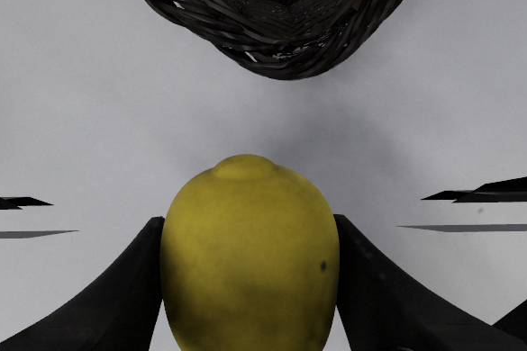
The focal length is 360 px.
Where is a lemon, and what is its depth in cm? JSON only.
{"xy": [277, 278], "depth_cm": 9.8}
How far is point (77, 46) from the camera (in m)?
0.228
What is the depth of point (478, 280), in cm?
24.8
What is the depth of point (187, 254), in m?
0.103
